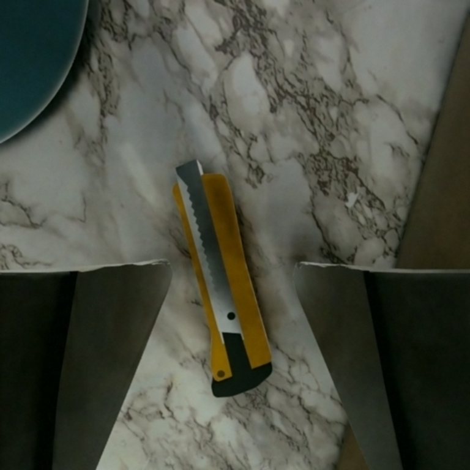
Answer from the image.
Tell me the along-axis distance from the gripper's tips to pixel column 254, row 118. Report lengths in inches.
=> 2.1 in
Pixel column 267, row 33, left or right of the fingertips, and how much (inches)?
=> Right 0.7 in
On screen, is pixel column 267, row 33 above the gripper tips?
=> Yes
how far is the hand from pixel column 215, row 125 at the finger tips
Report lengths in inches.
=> 3.0 in
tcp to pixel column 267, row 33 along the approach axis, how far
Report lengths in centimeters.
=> 7.3 cm
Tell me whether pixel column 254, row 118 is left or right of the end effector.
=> Right
